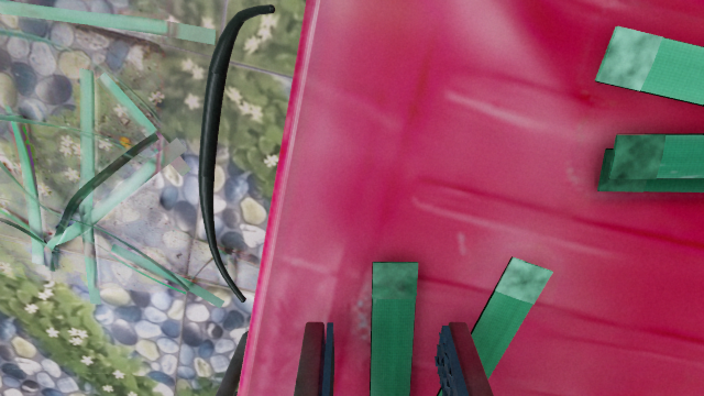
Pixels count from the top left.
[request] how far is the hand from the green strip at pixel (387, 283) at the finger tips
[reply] 2 cm
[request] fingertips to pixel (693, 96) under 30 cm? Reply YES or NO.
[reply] YES
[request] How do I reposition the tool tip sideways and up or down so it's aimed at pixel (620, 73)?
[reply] 7 cm to the right, 8 cm up
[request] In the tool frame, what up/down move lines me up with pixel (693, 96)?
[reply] 8 cm up
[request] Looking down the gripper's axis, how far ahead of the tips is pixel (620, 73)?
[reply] 3 cm
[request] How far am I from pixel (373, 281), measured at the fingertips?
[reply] 2 cm
